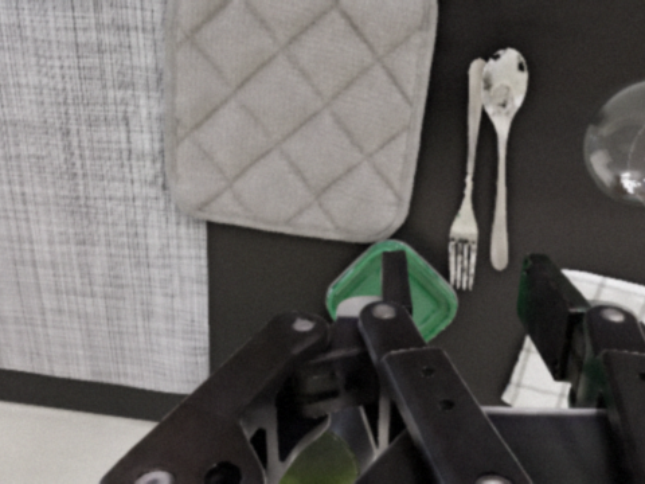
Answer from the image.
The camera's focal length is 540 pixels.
Estimate the true distance between the silver fork at (464, 221) and the silver spoon at (496, 84).
[A] 10.9 cm
[B] 23.3 cm
A
Range to the silver spoon at (496, 84)?
[A] 20.4 cm
[B] 77.2 cm
[C] 39.7 cm
[D] 150.1 cm
C
Please identify which of point (19, 170) and the silver fork at (464, 221) is nearest the camera.
[A] the silver fork at (464, 221)
[B] point (19, 170)
A
